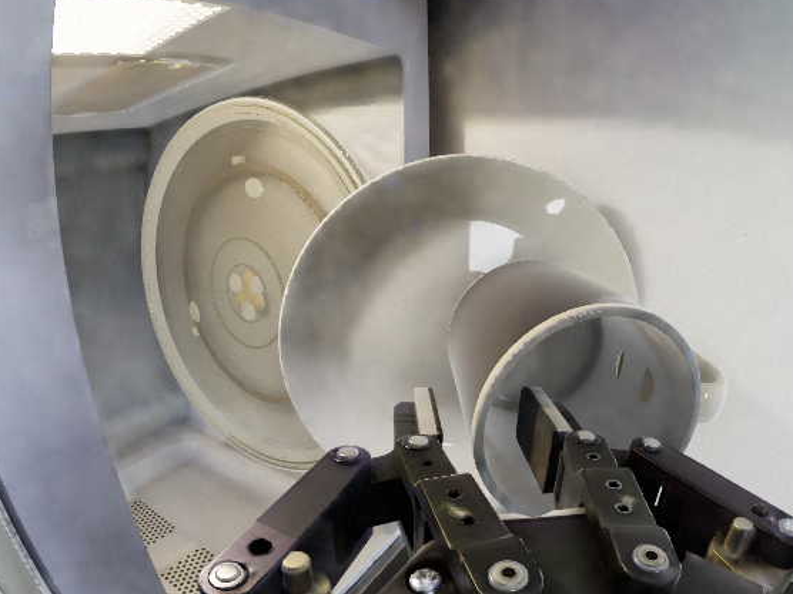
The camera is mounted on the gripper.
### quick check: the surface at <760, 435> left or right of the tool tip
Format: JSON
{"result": "right"}

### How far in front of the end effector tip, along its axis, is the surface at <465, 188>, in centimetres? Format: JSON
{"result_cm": 7.4}

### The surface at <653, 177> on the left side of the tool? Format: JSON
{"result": false}

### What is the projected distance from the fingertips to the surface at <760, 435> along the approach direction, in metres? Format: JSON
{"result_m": 0.027}

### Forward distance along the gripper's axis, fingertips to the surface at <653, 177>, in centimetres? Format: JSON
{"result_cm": 6.8}

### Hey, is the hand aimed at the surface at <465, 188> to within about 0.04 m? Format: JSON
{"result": false}

